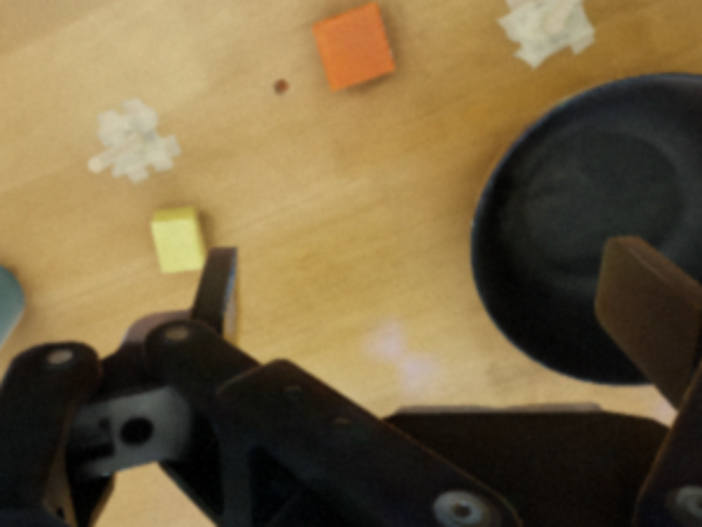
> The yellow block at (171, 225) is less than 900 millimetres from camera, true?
Yes
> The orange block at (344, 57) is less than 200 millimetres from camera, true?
No
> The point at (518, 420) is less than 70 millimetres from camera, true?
No
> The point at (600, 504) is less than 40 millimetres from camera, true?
No
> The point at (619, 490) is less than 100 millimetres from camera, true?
Yes
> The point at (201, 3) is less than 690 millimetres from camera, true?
Yes
